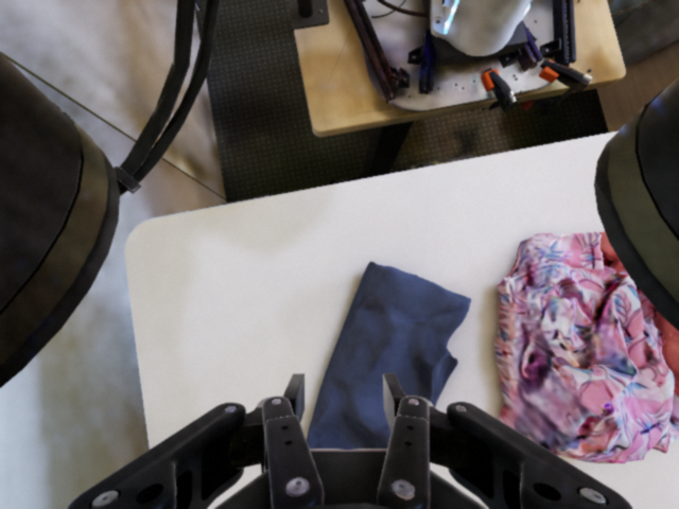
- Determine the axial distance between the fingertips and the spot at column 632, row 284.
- 12.5cm.
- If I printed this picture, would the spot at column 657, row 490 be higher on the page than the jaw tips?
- No.
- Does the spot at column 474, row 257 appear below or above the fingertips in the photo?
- Above.
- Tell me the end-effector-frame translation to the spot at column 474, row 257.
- 17.6cm right; 9.4cm up; 18.3cm forward.
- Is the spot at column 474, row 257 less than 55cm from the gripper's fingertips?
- Yes.
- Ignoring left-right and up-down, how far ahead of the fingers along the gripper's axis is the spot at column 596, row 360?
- 12.3cm.
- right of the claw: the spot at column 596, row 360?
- Yes.
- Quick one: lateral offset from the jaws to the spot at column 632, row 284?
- 31.9cm right.
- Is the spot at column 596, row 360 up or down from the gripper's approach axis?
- Down.
